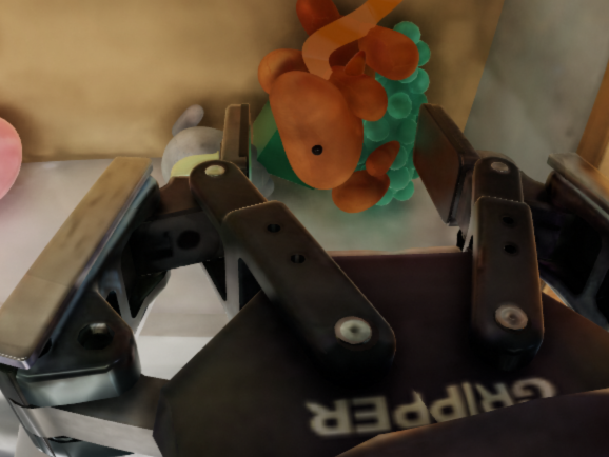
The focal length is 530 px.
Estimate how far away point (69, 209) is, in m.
0.218
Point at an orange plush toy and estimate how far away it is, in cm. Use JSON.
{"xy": [320, 102], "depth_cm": 15.5}
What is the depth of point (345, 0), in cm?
19.1
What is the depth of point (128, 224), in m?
0.104
